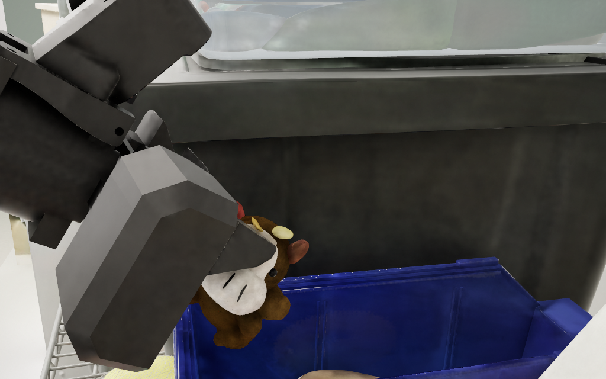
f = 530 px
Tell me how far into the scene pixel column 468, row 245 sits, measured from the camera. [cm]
50.3
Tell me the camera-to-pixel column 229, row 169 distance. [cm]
40.8
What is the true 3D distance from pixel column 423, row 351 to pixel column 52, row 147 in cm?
38.0
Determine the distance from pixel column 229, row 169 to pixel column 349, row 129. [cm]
9.8
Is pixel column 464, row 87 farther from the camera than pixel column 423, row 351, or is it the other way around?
pixel column 423, row 351
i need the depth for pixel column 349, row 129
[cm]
38.4
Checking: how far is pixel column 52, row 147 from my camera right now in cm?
18.5
